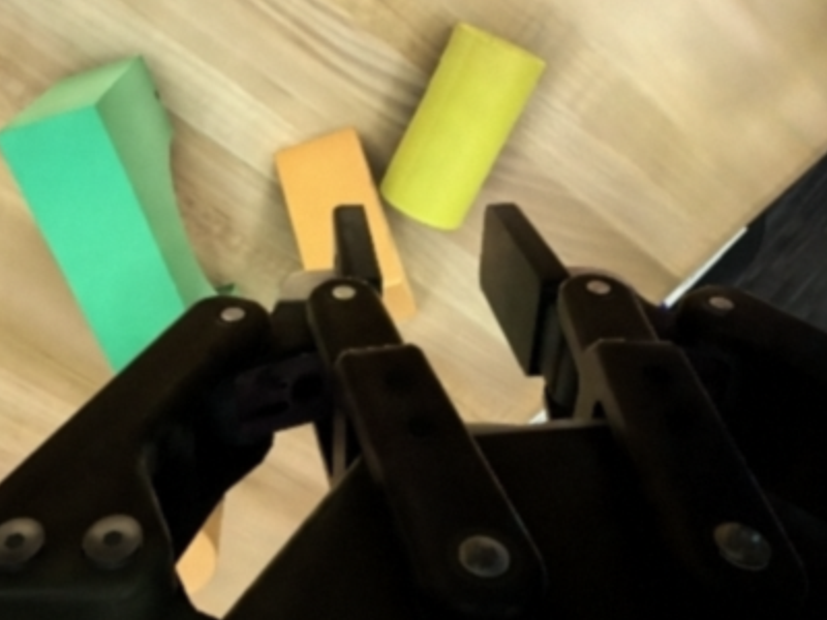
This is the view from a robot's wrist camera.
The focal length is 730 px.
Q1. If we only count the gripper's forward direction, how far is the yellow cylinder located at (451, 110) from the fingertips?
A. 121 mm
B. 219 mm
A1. A

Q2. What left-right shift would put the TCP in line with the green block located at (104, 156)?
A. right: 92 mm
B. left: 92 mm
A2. B

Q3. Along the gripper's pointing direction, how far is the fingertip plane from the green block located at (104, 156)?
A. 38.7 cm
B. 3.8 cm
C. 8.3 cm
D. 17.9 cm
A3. C

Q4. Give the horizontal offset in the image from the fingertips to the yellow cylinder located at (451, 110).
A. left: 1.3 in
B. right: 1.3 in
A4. B

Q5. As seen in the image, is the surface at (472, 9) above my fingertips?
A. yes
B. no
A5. A

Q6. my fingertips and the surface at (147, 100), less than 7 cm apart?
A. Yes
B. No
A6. B

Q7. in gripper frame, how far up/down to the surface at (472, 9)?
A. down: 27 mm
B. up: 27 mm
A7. B

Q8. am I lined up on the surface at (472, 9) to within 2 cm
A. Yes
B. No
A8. B

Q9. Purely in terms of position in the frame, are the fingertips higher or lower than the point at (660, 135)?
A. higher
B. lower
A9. B

